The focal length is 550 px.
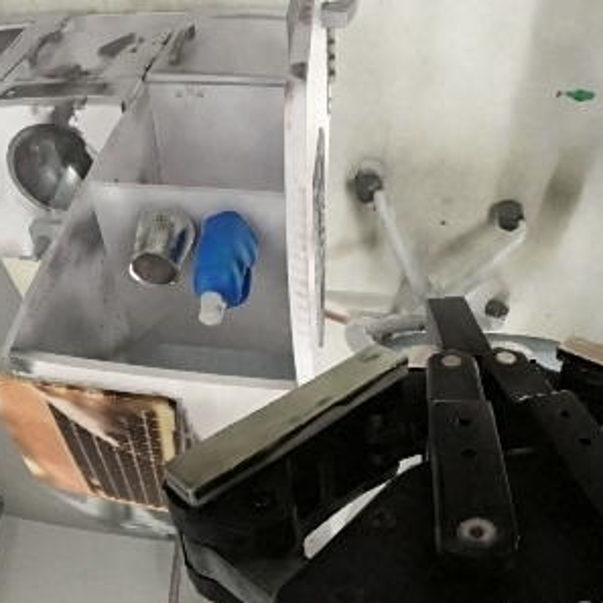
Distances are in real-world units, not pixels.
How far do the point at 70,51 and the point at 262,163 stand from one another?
375 millimetres

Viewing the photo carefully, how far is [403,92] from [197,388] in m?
0.90

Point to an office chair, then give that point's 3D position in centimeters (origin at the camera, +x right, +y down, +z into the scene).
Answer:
(362, 183), at (13.8, -26.7, 121.3)

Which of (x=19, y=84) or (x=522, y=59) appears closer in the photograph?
(x=19, y=84)

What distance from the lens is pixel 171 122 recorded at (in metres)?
0.76

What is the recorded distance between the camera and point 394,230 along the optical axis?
120.2cm

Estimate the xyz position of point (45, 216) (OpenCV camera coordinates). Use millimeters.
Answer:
(-408, -126, 795)

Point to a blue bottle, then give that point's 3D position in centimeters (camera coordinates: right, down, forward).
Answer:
(220, 254), at (-7.8, -4.4, 52.1)

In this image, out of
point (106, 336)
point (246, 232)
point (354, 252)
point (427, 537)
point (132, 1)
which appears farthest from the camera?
point (354, 252)

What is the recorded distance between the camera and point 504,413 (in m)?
0.11

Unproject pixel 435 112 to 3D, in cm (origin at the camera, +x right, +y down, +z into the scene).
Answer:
(29.3, -41.4, 112.2)

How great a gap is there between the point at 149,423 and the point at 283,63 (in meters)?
0.54

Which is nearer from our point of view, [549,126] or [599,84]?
[599,84]

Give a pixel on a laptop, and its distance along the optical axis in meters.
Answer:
[63,441], 0.504 meters

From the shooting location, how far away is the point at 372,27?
981mm

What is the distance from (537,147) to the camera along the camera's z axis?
1.17 m

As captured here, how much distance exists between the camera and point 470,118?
112.7 centimetres

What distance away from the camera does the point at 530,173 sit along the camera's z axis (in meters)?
1.23

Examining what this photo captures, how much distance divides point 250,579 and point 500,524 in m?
0.04

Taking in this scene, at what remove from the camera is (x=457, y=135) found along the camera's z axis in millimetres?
1162
